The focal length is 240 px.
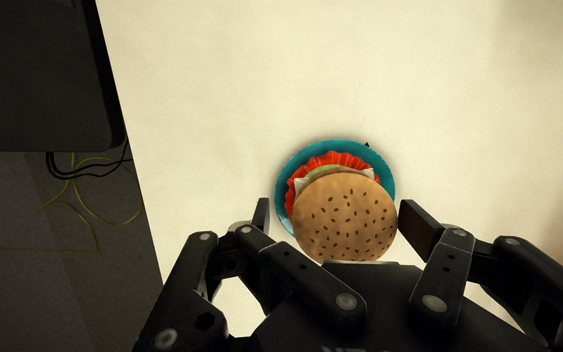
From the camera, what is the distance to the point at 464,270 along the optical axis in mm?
81

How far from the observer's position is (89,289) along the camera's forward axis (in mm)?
1294

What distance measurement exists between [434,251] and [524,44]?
0.573ft

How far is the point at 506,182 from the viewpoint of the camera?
0.195m

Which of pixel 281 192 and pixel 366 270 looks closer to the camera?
pixel 366 270

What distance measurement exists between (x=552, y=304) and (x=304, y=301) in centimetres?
8.6

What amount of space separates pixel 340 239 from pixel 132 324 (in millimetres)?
1727

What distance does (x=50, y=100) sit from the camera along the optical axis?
0.214 meters

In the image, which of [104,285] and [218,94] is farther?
[104,285]

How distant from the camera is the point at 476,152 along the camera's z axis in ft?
0.615

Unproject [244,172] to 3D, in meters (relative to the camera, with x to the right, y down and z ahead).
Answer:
(-0.031, -0.003, 0.201)

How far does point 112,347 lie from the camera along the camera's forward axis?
56.68 inches

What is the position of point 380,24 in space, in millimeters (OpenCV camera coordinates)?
(68, -103, 162)

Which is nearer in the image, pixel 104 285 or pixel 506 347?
pixel 506 347

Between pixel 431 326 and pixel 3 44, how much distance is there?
1.124 feet

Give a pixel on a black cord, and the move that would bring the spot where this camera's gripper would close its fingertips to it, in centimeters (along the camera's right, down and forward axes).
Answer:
(47, 163), offset (-26.9, -3.2, 6.7)

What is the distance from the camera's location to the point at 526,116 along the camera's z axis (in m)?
0.177

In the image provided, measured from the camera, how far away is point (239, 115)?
18.6cm

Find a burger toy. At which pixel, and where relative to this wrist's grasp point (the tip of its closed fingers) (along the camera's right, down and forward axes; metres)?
(319, 194), offset (-0.012, -0.008, -0.029)
